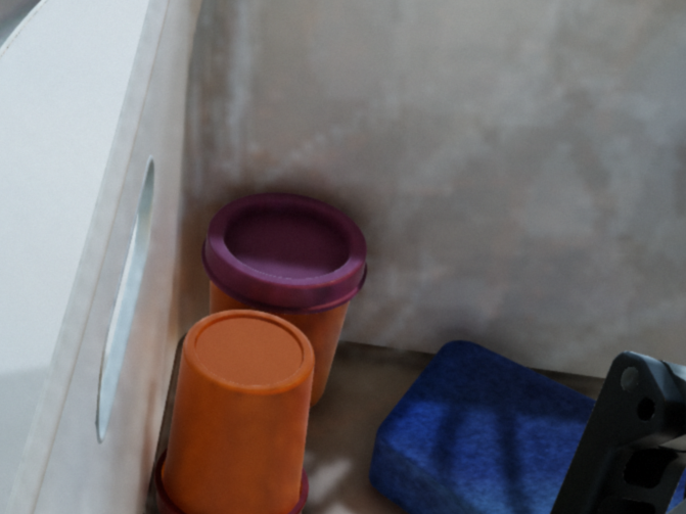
(1) How much distance separates the camera from the spot at pixel (190,127)? Measure in cm.
Solution: 61.9
(2) How far is the spot at pixel (242,305) from the orange tub at (231,364)? Measure in cm.
Solution: 4.4
(3) Can you tell how far the orange tub at (231,364) is from the camera? Measure in cm.
Solution: 57.5
(4) Camera distance of the spot at pixel (249,493)? Measure in cm.
Solution: 58.6
(5) What distance is the spot at pixel (532,123) from the camera at? Measure in cm.
Solution: 62.5
(6) i need the depth for the spot at pixel (253,410)
Measure in cm.
Solution: 56.9
(7) need distance the spot at pixel (249,493) to the spot at pixel (190,127)
Measure in cm.
Solution: 10.9
(8) What's the camera's distance to the spot at pixel (321,305)? Measure in cm.
Solution: 61.1
